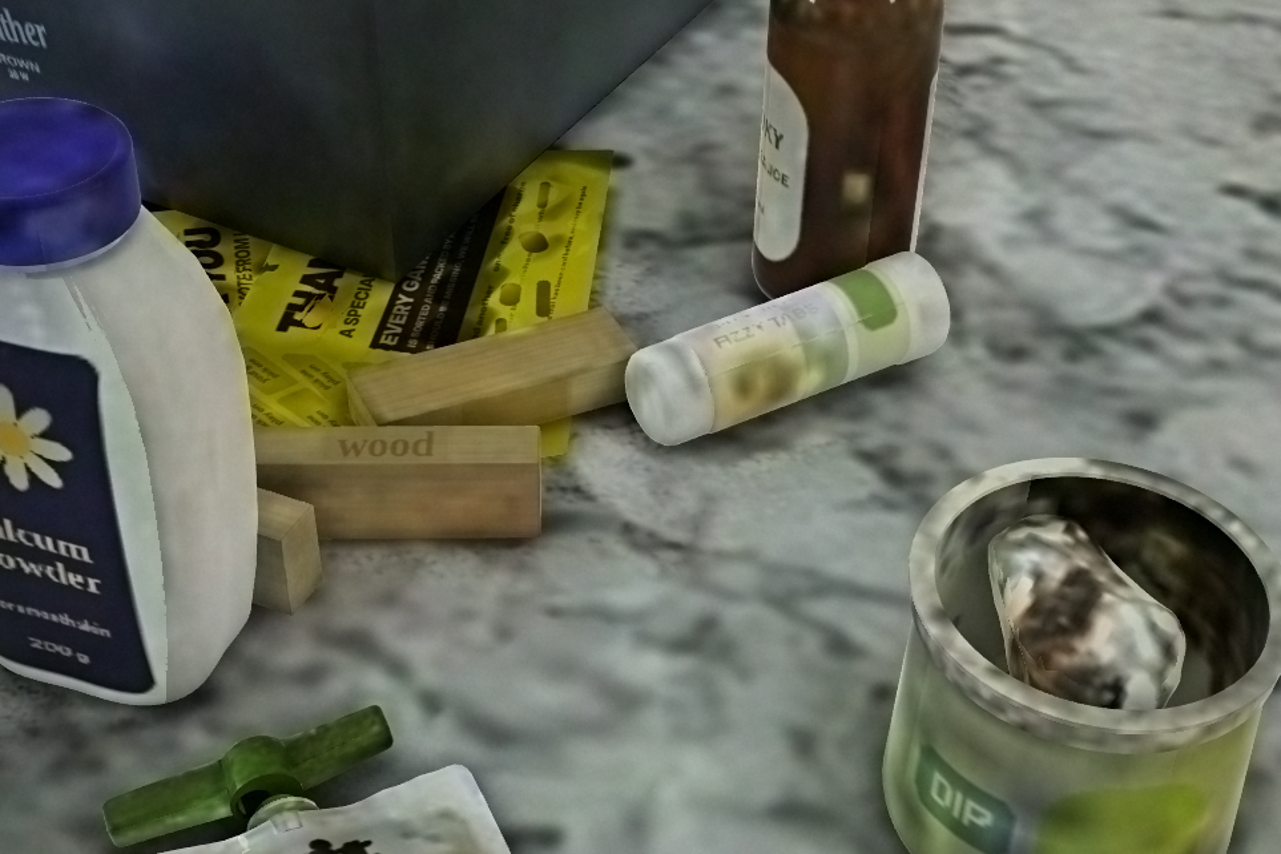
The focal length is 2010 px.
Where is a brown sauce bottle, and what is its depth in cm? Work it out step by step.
Position in the image: (869, 48)
Edges: (767, 30), (941, 42)
Size in the image = √((941 - 767)² + (42 - 30)²) = 174 px
Real size ≈ 4.8 cm
Distance from the camera = focal length × real size / size in the image = 2010 × 4.8 / 174 = 55.4 cm
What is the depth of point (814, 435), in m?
0.547
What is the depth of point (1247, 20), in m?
0.759
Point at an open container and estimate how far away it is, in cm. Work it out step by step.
Position in the image: (1134, 696)
Edges: (907, 640), (1251, 752)
Size in the image = √((1251 - 907)² + (752 - 640)²) = 362 px
Real size ≈ 7.3 cm
Distance from the camera = focal length × real size / size in the image = 2010 × 7.3 / 362 = 40.5 cm
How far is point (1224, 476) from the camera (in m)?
0.543
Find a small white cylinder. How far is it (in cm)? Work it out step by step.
Position in the image: (754, 369)
Edges: (630, 406), (945, 291)
Size in the image = √((945 - 630)² + (406 - 291)²) = 335 px
Real size ≈ 9.4 cm
Distance from the camera = focal length × real size / size in the image = 2010 × 9.4 / 335 = 56.4 cm
